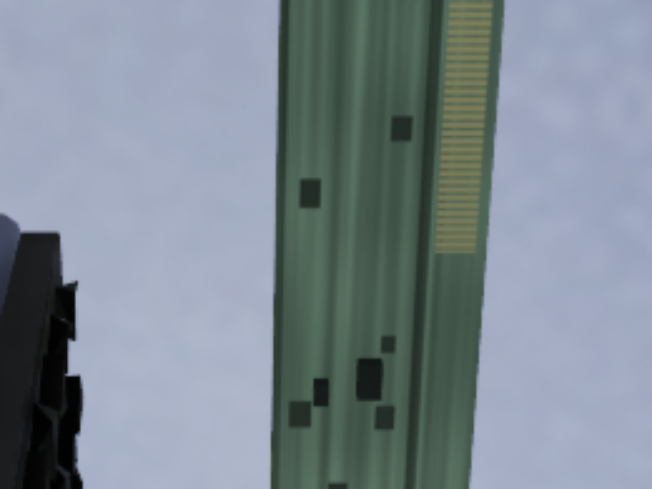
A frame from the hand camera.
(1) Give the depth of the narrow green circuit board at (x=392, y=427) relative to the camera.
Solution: 102 millimetres
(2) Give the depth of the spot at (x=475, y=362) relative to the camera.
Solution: 101 millimetres
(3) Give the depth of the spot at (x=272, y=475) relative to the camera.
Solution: 103 millimetres
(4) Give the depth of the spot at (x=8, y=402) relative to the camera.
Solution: 73 millimetres
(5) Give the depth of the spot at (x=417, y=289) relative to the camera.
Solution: 98 millimetres
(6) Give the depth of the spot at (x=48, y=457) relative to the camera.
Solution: 76 millimetres
